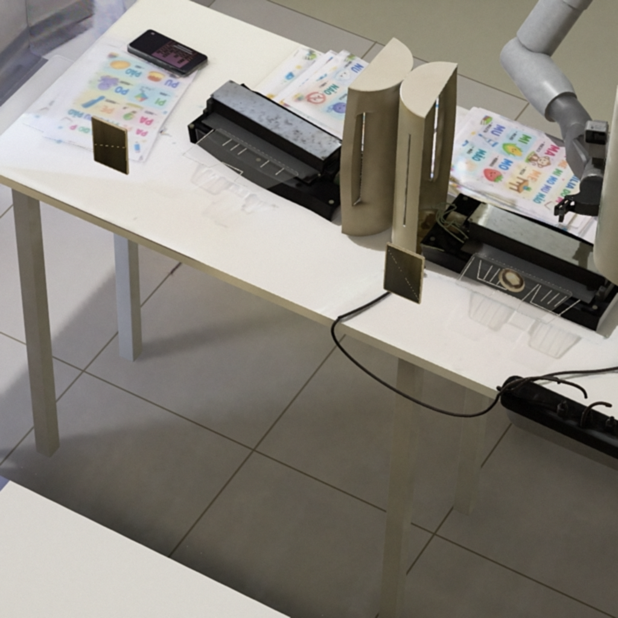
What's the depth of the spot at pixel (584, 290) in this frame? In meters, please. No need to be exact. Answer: 4.3 meters
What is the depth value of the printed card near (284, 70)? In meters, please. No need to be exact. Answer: 4.8 meters
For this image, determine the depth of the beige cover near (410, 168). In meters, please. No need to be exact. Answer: 4.2 meters
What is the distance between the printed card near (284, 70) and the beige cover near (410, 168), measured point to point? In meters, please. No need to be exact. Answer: 0.6 meters
